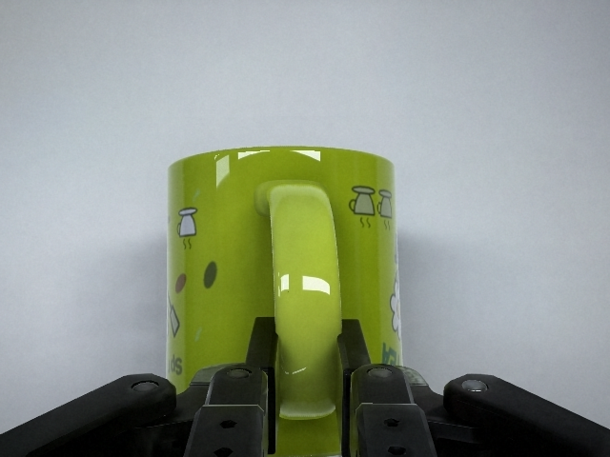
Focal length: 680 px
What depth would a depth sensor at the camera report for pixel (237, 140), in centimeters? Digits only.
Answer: 34.1
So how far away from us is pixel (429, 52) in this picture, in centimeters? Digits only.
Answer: 35.3
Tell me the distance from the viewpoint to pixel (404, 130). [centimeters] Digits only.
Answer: 34.2
